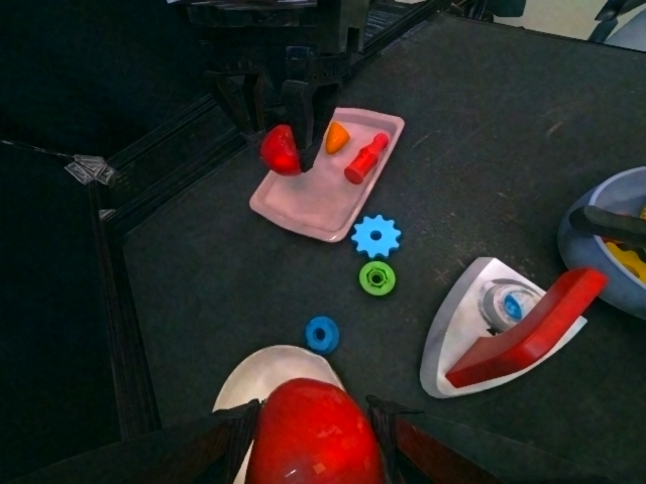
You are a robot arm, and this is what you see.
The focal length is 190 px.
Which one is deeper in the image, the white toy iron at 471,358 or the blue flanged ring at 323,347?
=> The blue flanged ring.
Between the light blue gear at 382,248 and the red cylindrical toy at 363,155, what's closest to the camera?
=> The light blue gear.
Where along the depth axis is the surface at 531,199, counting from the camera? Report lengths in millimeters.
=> 207 millimeters.
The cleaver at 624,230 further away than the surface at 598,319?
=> Nope.
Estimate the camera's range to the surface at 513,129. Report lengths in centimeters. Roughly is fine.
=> 25 centimeters.
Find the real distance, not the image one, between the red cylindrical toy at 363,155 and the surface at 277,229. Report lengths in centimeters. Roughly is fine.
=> 15 centimeters.
